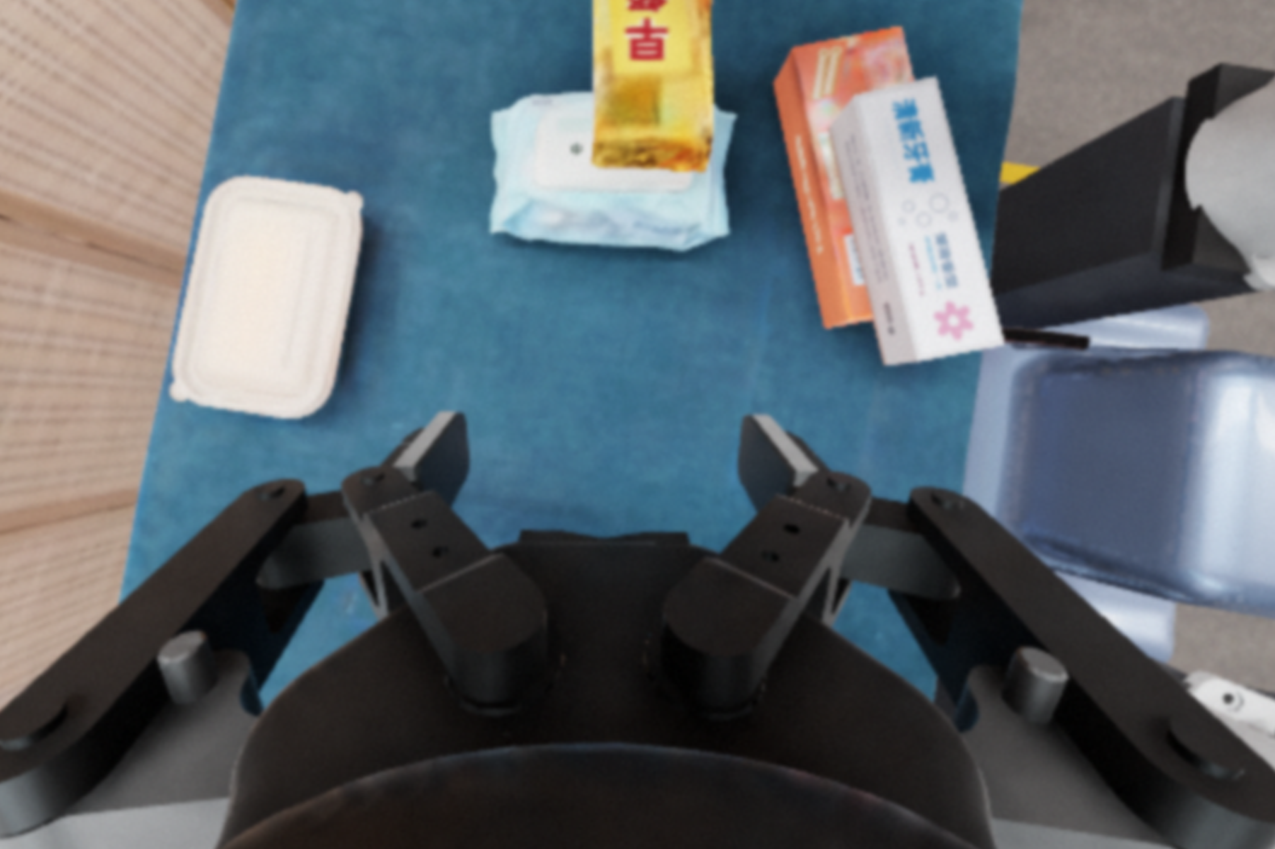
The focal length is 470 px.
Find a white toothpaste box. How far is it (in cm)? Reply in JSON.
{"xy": [918, 276], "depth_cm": 32.6}
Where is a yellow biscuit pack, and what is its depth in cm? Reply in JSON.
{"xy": [649, 44], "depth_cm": 22.6}
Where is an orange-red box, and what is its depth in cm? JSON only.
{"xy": [823, 216], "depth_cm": 37.5}
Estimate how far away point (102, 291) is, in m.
0.708
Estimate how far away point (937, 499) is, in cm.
9.3
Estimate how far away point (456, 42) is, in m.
0.430
